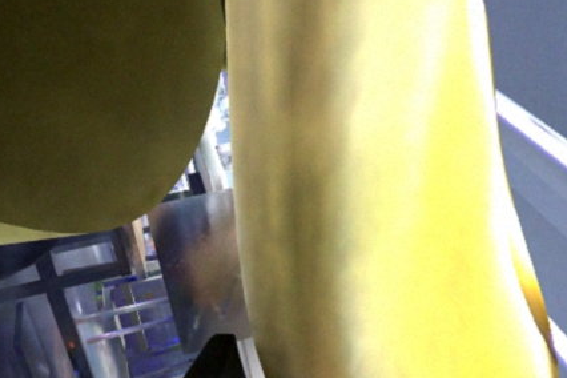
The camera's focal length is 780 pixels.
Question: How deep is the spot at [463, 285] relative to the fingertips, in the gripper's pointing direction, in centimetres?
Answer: 7.4 centimetres.

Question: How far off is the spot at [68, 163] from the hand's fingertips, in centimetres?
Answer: 8.7 centimetres.

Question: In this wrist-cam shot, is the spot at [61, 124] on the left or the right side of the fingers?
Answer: Left.

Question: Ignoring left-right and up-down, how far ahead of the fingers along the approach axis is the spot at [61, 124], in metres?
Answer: 0.057 metres.

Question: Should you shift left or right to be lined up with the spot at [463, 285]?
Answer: Right.

